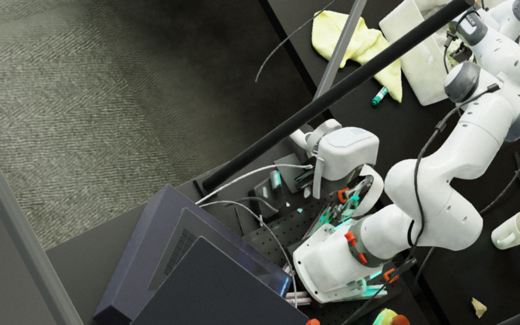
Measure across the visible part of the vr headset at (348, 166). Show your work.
Actual span ≈ 21.8 cm
Edges: (348, 126), (348, 217)
Span in the image = 217 − 126 = 91 px
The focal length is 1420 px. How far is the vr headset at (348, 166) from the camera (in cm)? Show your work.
Distance = focal length × actual span / span in the image = 1420 × 21.8 / 91 = 340.2 cm
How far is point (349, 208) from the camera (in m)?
3.47
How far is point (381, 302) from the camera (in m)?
3.49
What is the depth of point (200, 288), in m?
2.92
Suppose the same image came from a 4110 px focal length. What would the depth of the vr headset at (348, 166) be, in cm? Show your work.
Distance = focal length × actual span / span in the image = 4110 × 21.8 / 91 = 984.6 cm
